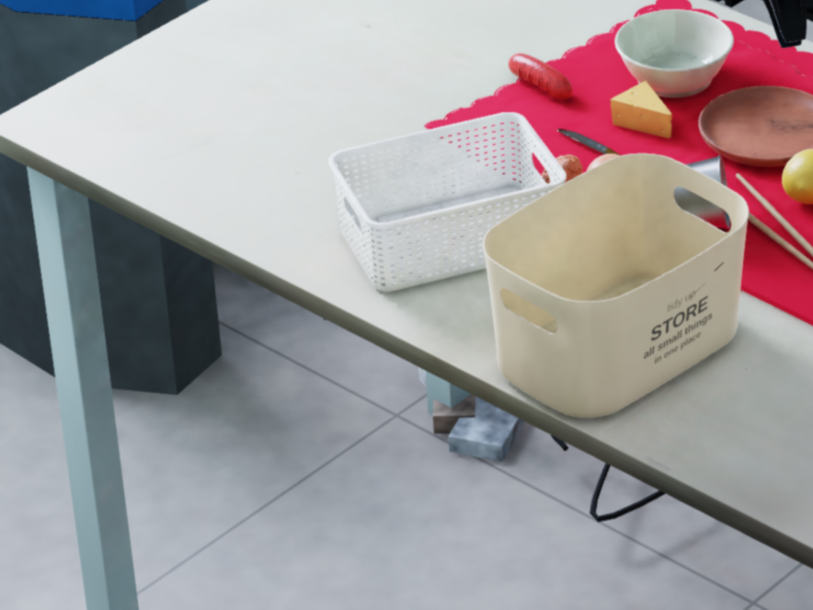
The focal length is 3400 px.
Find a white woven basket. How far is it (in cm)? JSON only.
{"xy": [430, 254], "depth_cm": 341.8}
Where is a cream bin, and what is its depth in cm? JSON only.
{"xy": [598, 326], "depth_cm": 317.3}
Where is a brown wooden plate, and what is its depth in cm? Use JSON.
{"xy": [750, 121], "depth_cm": 365.7}
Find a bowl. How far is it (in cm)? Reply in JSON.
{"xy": [675, 36], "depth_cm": 377.7}
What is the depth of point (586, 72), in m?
3.766
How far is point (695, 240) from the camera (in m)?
3.375
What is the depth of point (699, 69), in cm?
367.4
